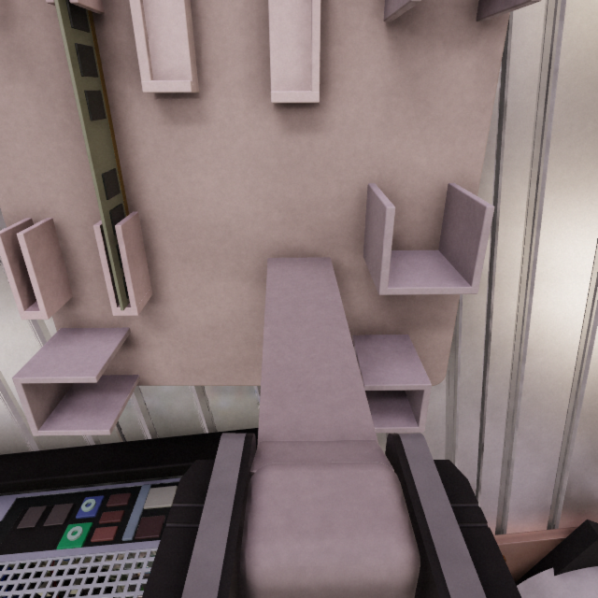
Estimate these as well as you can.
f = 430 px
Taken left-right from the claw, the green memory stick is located 8.0 centimetres left.
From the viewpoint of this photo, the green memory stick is 16.1 centimetres away.
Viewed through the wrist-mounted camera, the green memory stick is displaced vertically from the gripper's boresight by 5.9 centimetres up.
